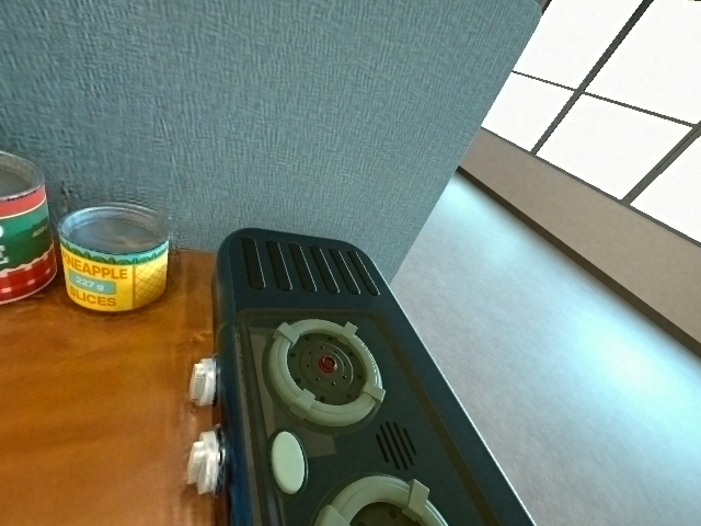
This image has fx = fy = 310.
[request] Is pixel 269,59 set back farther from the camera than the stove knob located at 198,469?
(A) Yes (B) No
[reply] A
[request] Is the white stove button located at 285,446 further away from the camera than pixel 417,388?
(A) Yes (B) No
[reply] B
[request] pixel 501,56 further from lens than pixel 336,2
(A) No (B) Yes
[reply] B
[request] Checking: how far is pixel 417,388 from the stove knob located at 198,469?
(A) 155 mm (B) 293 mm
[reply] A
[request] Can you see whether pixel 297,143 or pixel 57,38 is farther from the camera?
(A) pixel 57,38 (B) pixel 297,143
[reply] B
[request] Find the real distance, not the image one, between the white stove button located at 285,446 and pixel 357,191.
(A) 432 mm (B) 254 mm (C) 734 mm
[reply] B
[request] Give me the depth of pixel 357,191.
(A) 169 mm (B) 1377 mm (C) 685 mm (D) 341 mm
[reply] D
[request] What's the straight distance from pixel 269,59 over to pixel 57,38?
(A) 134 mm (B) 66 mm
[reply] A
